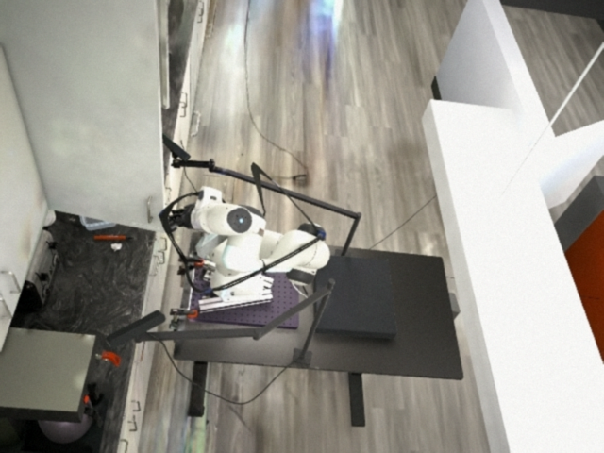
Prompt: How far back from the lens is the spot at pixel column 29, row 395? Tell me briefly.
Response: 1.52 metres from the camera.

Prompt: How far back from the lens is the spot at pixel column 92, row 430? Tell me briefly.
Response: 1.90 metres from the camera.

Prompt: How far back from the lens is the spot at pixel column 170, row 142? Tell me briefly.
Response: 2.37 metres from the camera.

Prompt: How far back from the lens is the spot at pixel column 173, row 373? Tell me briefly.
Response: 2.98 metres from the camera.

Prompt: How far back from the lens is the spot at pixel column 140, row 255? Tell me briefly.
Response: 2.36 metres from the camera.

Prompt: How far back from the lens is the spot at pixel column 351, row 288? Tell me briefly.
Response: 2.51 metres from the camera.

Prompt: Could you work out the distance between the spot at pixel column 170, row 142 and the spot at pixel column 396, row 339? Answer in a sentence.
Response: The distance is about 1.26 metres.

